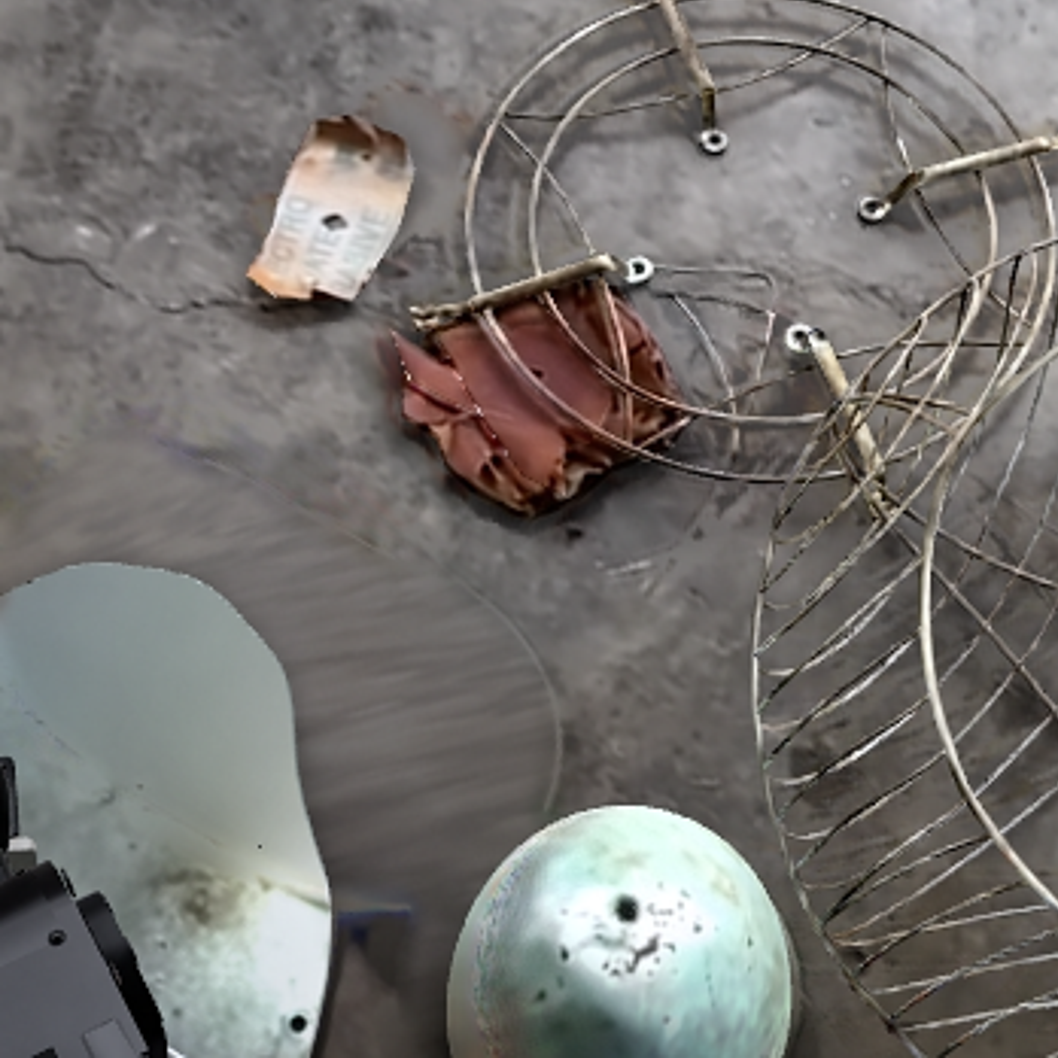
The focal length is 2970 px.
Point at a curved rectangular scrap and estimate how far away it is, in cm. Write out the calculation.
Pixel: (323, 186)
Opposite edges: (279, 192), (395, 238)
Apparent span = sqrt((395 - 279)**2 + (238 - 192)**2) = 125 px
Physical span ~ 5.1 cm
Depth = focal length * physical span / apparent span = 2970 * 5.1 / 125 = 121.2 cm
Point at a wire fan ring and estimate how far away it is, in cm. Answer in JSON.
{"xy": [424, 317], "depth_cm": 114.3}
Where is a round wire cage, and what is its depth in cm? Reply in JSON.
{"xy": [1016, 861], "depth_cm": 93.5}
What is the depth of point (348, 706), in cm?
106.9
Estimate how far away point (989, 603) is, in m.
1.115
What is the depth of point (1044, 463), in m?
1.149
